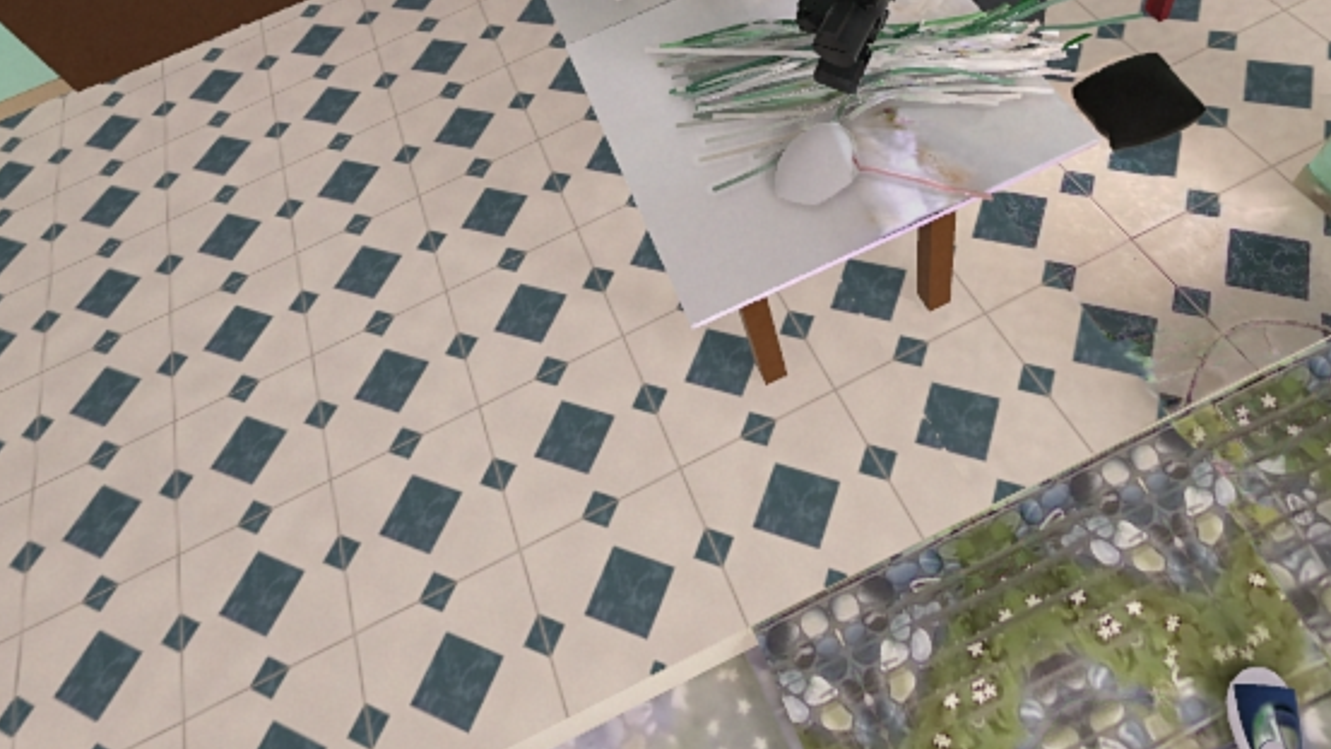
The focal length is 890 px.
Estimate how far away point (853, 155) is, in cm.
125.0
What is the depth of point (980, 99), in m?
1.270
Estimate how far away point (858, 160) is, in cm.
125.3
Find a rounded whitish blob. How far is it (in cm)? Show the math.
Pixel: (800, 177)
Endpoints: (775, 185), (856, 144)
Apparent span = √((856 − 775)² + (185 − 144)²) = 91 px
Real span ≈ 12.9 cm
Depth = focal length × real span ÷ apparent span = 890 × 12.9 ÷ 91 = 126.2 cm
